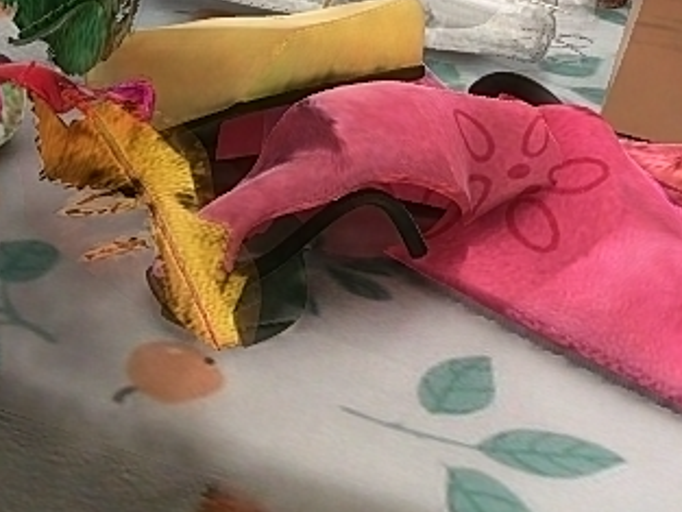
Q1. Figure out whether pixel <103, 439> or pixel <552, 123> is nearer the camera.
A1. pixel <103, 439>

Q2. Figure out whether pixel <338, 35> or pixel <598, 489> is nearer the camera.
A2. pixel <598, 489>

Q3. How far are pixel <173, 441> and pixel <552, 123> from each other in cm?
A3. 16.3 centimetres

